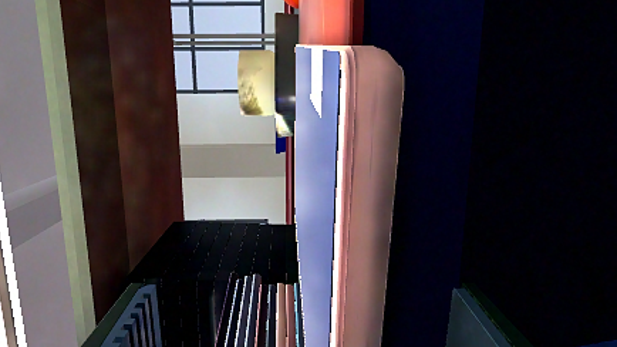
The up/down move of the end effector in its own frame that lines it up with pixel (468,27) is 9 cm up.
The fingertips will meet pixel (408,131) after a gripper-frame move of 5 cm to the right, 5 cm up and 6 cm forward.
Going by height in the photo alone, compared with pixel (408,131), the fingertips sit lower.
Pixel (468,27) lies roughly 13 cm from the fingertips.
